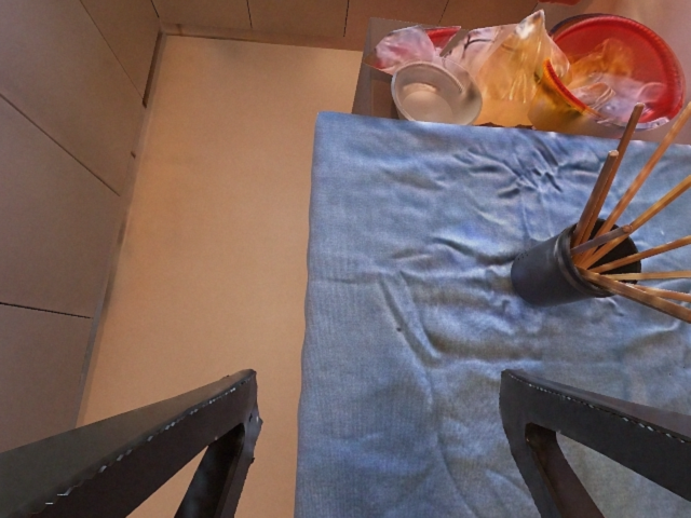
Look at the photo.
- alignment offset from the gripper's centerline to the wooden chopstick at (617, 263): right: 27.2 cm and down: 2.2 cm
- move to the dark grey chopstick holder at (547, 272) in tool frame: right: 21.0 cm, down: 3.4 cm and forward: 26.3 cm
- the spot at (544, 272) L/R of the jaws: right
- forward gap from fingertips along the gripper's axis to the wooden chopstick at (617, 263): 25.0 cm
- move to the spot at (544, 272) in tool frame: right: 20.9 cm, down: 3.5 cm and forward: 26.8 cm
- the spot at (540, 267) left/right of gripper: right
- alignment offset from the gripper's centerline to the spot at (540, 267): right: 20.8 cm and down: 3.1 cm
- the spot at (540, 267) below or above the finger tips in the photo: above
